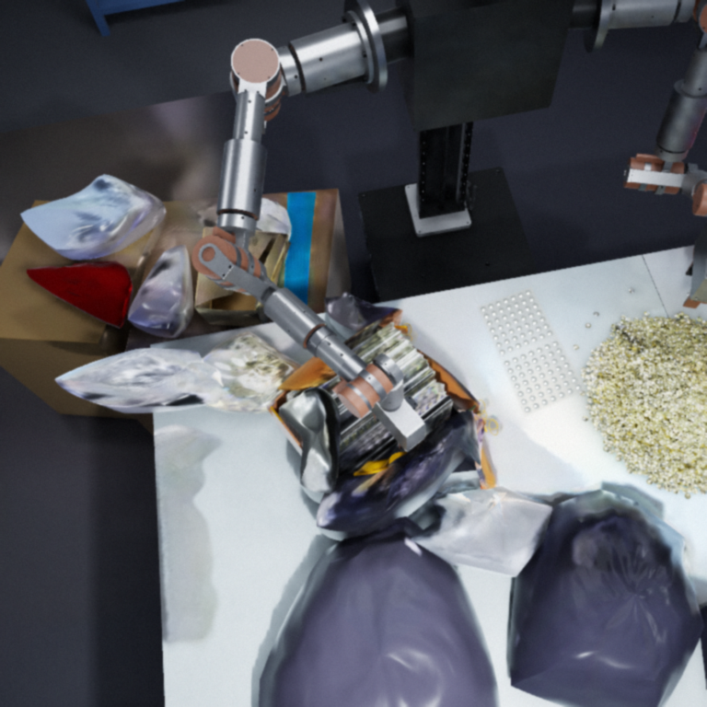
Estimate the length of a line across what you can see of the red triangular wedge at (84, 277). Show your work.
Actual size ≈ 13.0 cm
Opposite edges: (71, 304), (93, 262)
Size in the image = √((93 - 71)² + (304 - 262)²) = 47 px
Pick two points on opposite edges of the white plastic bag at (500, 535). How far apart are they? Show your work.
Actual size ≈ 20.2 cm
Opposite edges: (436, 508), (536, 550)
Size in the image = √((536 - 436)² + (550 - 508)²) = 108 px
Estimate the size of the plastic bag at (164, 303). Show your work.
Actual size ≈ 23.6 cm
Opposite edges: (150, 333), (188, 256)
Size in the image = √((188 - 150)² + (333 - 256)²) = 86 px
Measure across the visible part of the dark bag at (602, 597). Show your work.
Actual size ≈ 31.5 cm
Opposite edges: (512, 597), (695, 597)
Size in the image = 695 - 512 = 183 px
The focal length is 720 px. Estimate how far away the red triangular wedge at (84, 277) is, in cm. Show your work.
Depth = focal length × actual size / size in the image = 720 × 13.0 / 47 = 199.1 cm
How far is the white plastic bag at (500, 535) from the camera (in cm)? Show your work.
Depth = focal length × actual size / size in the image = 720 × 20.2 / 108 = 134.7 cm
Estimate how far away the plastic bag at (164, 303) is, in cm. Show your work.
Depth = focal length × actual size / size in the image = 720 × 23.6 / 86 = 197.6 cm
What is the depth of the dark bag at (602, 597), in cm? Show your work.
Depth = focal length × actual size / size in the image = 720 × 31.5 / 183 = 123.9 cm
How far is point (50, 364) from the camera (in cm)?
204.8
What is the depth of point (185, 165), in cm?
288.1
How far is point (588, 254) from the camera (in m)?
2.574
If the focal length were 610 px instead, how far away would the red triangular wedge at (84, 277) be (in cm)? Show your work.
Depth = focal length × actual size / size in the image = 610 × 13.0 / 47 = 168.7 cm
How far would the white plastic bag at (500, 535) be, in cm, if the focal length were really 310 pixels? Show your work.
Depth = focal length × actual size / size in the image = 310 × 20.2 / 108 = 58.0 cm
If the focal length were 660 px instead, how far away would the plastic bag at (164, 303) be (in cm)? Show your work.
Depth = focal length × actual size / size in the image = 660 × 23.6 / 86 = 181.1 cm
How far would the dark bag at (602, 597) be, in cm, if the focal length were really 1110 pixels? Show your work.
Depth = focal length × actual size / size in the image = 1110 × 31.5 / 183 = 191.1 cm
